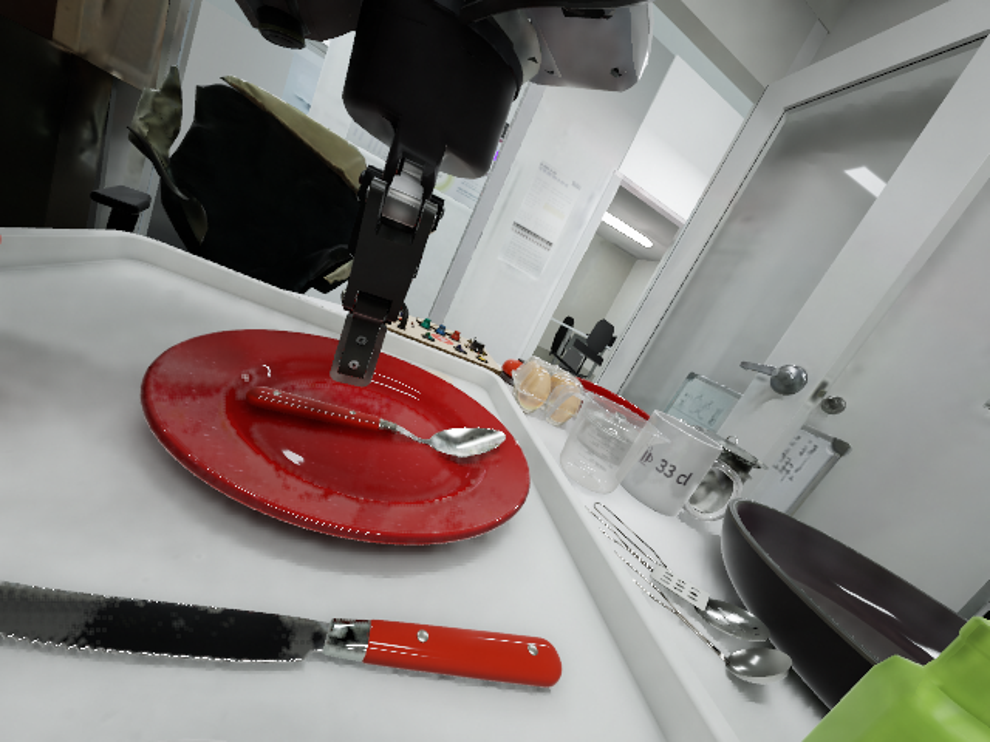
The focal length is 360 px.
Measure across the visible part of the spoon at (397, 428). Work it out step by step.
Actual span: about 18.2 cm
Edge pixels: (247, 400), (496, 447)
Span in pixels = sqrt((496 - 247)^2 + (447 - 400)^2) = 253 px
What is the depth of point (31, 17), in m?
0.794
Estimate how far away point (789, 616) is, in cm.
23.9
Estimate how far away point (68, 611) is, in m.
0.106
